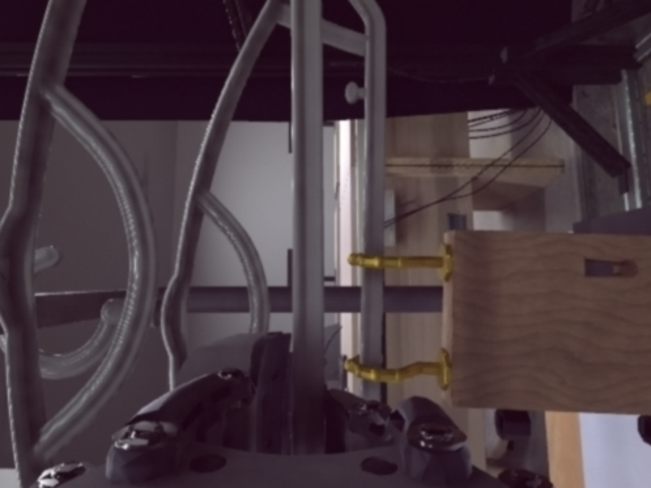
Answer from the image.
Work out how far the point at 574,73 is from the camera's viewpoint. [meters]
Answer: Approx. 1.151 m
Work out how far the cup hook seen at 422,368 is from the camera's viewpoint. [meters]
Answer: Approx. 0.204 m
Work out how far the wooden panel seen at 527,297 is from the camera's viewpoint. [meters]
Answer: Approx. 0.200 m
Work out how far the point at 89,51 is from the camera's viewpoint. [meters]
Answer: Approx. 1.129 m
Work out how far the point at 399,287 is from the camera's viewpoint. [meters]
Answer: Approx. 0.323 m
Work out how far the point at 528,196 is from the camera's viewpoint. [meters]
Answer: Approx. 1.729 m
